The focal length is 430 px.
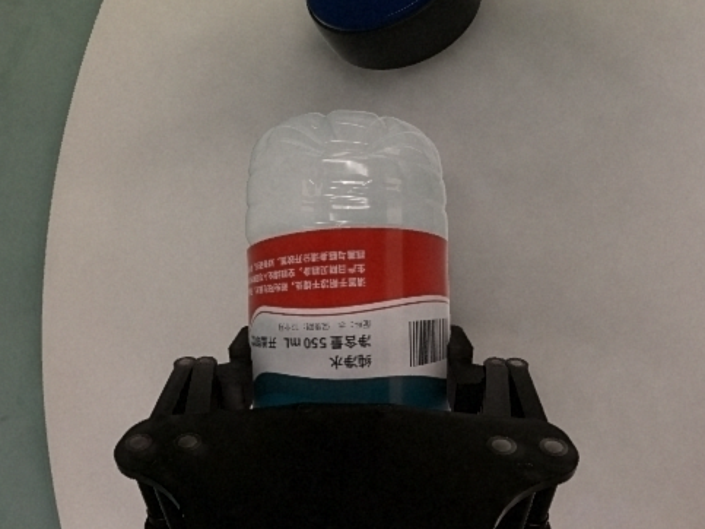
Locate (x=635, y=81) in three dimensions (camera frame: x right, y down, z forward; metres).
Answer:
(0.118, -0.079, 0.142)

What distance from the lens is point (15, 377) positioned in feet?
1.066

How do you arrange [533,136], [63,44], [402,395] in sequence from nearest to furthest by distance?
[402,395] → [533,136] → [63,44]

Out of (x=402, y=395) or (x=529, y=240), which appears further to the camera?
(x=529, y=240)

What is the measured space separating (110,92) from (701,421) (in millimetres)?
457

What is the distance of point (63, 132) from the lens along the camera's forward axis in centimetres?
36.1

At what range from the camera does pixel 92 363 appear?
299mm

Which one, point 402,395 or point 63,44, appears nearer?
point 402,395

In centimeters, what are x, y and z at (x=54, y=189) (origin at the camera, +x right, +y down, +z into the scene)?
(-30.0, -7.9, 35.7)

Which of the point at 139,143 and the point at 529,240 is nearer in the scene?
the point at 529,240

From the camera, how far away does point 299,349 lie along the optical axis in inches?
4.27

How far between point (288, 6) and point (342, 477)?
0.843ft

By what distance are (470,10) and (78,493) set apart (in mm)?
490

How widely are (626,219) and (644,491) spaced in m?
0.111

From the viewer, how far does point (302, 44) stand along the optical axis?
0.725 feet

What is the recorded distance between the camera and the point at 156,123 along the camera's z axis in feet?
0.909

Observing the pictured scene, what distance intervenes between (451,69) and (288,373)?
0.497 ft

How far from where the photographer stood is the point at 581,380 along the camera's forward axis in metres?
0.147

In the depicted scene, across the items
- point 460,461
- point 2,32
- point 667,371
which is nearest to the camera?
point 460,461

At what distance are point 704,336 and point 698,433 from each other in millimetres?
39

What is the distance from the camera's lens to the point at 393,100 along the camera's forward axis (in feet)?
0.633

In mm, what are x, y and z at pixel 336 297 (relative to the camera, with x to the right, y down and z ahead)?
(-4, 8, 107)

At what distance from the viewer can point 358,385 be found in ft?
0.347
